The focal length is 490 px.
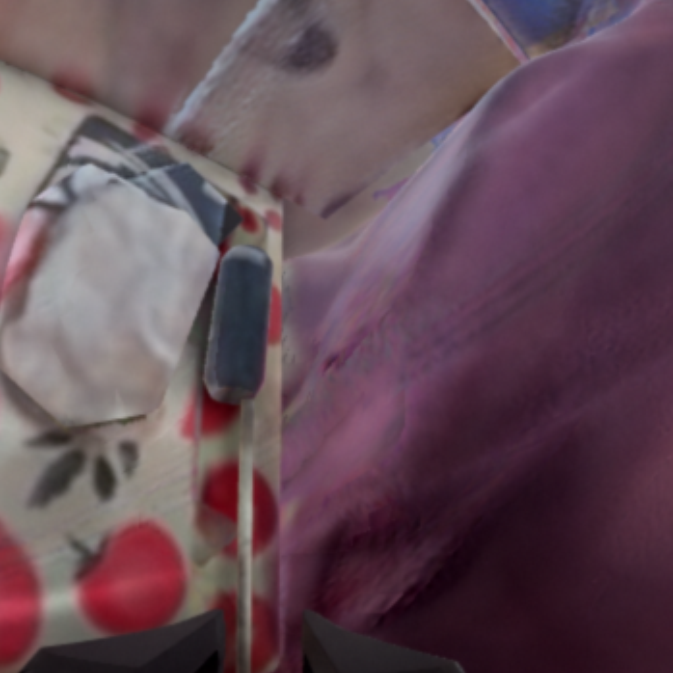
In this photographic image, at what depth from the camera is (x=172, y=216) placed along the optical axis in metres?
0.147

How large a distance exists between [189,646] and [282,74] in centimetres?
20.2

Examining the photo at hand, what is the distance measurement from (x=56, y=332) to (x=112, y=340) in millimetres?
16

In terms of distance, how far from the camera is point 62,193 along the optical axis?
13.3 centimetres

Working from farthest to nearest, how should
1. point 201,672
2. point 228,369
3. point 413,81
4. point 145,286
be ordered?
point 413,81
point 228,369
point 145,286
point 201,672

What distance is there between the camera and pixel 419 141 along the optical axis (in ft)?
0.740

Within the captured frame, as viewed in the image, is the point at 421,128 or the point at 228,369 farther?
the point at 421,128

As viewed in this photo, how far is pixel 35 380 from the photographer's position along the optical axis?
0.378 feet

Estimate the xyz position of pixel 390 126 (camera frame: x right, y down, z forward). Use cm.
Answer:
(2.7, -9.9, 21.6)

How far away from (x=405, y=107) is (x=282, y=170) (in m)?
0.069

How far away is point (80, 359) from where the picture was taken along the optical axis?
0.393ft

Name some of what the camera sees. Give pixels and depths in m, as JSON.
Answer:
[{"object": "crumpled tissue", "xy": [126, 309], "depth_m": 0.130}, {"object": "dark grey bar", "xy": [236, 290], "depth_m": 0.179}]

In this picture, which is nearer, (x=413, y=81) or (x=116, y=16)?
(x=116, y=16)

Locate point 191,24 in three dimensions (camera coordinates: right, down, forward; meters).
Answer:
(-0.053, -0.123, 0.159)

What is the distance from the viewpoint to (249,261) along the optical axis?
0.612 ft

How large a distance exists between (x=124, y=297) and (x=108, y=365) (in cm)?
2.0

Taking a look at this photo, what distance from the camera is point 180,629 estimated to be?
87 millimetres

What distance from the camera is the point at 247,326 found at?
0.172 metres
